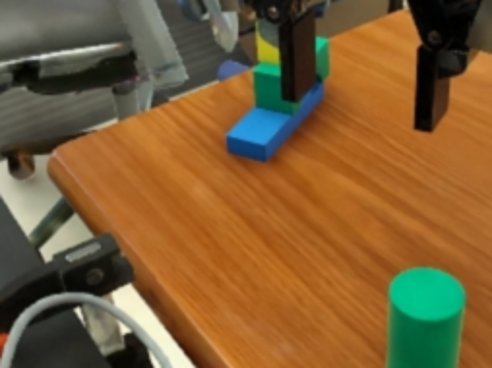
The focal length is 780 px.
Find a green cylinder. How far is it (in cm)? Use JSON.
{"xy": [411, 353], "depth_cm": 31.4}
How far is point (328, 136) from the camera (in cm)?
52.2
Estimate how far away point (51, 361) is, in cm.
39.5
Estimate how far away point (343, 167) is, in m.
0.491
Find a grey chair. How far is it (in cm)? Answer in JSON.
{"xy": [62, 28], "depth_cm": 131.3}
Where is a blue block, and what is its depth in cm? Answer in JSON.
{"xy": [260, 140], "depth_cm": 50.0}
